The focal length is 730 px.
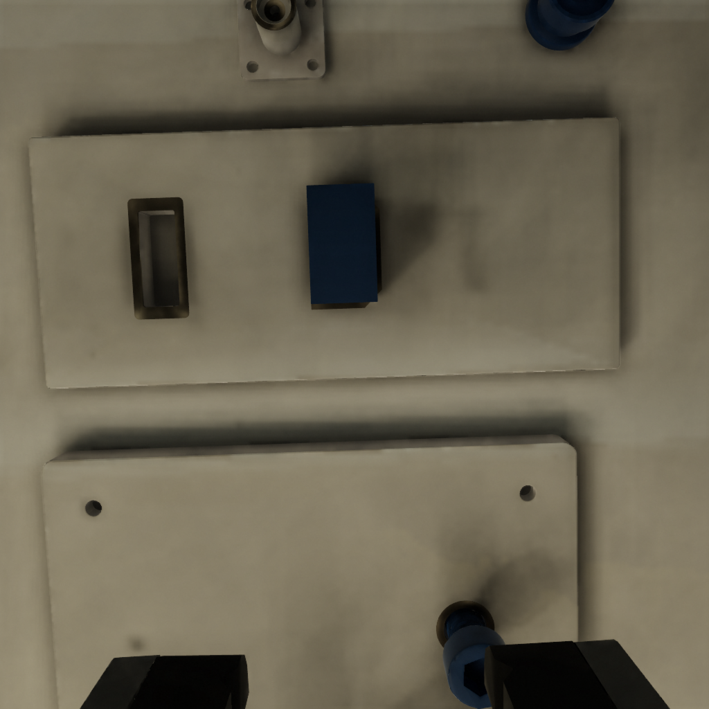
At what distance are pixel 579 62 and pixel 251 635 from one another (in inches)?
5.43

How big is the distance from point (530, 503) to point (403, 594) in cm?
3.3

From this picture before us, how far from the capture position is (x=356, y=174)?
0.474ft

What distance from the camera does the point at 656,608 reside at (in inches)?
6.37

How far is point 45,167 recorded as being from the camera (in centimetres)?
14.4

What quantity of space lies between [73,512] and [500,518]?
8.9 centimetres

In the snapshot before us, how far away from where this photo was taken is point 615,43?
0.150 metres

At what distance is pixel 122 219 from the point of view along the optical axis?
5.72 inches

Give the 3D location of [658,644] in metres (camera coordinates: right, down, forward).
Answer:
(0.068, 0.065, 0.163)

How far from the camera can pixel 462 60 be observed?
15.1cm

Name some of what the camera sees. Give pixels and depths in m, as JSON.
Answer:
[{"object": "blue block", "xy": [334, 226], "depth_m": 0.130}]

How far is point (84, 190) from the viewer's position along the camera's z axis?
5.69 inches

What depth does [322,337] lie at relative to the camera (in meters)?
0.148

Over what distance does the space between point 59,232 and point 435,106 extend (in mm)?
81

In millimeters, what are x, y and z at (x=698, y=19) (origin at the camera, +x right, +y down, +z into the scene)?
(71, -69, 150)
